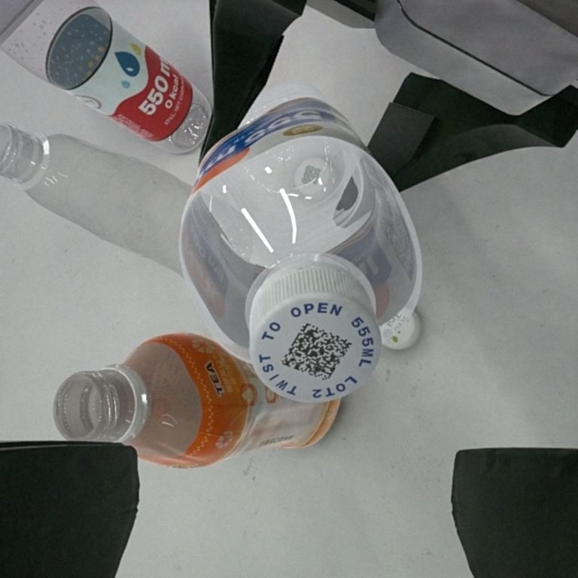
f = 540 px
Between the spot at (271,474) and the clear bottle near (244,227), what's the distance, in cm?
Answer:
30.3 cm
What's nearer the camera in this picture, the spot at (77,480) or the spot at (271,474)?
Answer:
The spot at (77,480)
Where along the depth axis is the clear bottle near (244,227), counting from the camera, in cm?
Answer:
13.7 cm
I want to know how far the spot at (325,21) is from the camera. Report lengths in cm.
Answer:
44.2 cm
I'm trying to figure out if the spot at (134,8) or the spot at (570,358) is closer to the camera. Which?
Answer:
The spot at (570,358)
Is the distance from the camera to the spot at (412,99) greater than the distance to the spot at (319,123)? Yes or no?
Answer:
Yes
